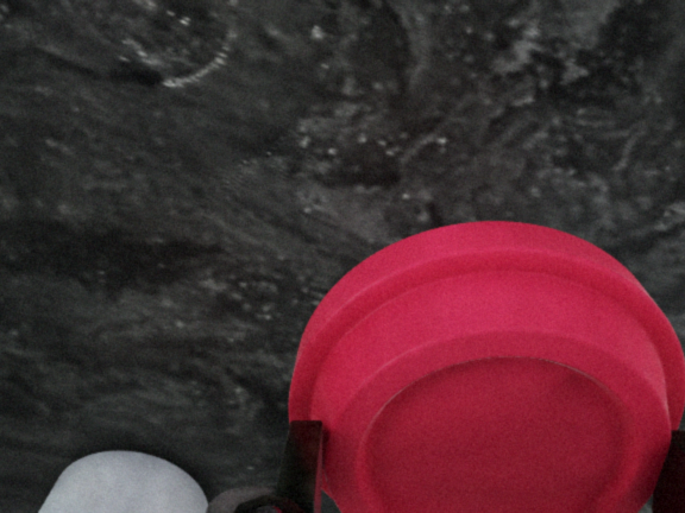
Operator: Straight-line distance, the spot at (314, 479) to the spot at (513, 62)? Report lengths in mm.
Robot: That's roughly 136 millimeters.
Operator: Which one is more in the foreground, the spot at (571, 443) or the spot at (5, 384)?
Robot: The spot at (571, 443) is in front.
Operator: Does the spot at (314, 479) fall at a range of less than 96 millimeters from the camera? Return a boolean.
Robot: False
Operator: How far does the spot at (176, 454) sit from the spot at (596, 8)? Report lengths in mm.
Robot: Straight line: 231 millimeters.
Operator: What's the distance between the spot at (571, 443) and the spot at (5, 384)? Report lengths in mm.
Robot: I get 220 millimeters.
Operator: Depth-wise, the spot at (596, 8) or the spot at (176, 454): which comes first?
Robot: the spot at (596, 8)
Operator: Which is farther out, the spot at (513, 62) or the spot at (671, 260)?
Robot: Probably the spot at (671, 260).
